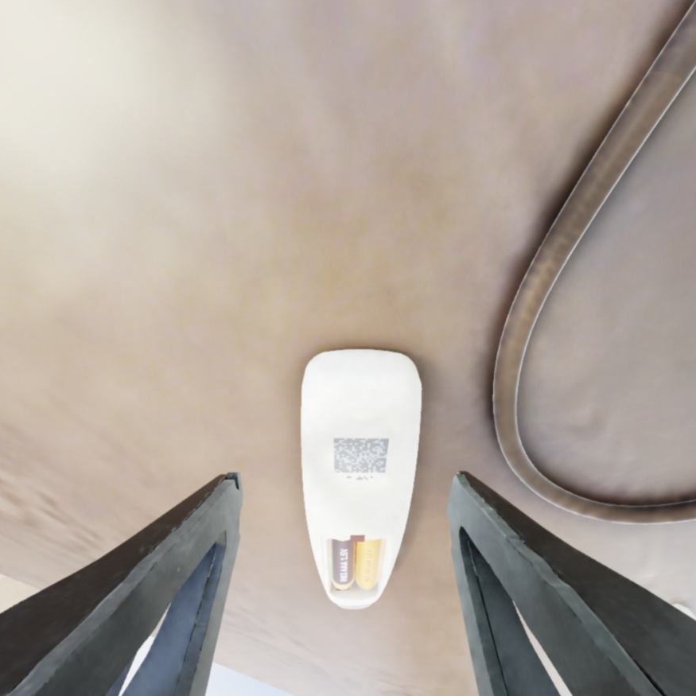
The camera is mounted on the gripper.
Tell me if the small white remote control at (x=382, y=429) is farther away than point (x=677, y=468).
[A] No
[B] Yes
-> A
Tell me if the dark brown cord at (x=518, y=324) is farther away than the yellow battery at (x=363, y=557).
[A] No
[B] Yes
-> A
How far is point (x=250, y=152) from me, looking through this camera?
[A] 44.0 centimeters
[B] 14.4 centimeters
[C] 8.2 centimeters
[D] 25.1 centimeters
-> C
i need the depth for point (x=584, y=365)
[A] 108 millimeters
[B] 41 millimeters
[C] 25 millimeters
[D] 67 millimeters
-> A
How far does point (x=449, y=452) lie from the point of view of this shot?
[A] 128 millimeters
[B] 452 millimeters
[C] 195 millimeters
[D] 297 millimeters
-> A
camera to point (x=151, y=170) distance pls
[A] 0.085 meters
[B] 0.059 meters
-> A
